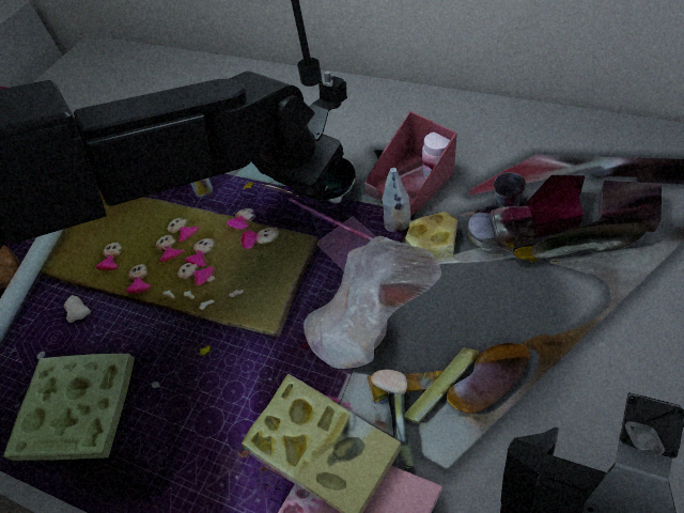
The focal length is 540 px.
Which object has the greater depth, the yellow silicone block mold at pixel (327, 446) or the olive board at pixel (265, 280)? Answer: olive board
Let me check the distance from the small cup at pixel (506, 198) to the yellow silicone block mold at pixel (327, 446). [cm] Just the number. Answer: 36
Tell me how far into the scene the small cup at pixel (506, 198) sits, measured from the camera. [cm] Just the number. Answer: 65
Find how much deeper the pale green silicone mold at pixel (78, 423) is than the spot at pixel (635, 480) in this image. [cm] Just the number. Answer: 27
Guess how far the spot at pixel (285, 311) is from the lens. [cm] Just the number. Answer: 62
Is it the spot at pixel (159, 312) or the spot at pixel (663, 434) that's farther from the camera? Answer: spot at pixel (159, 312)
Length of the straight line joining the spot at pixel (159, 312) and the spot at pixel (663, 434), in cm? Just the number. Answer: 54
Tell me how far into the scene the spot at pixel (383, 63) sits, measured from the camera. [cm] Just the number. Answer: 89
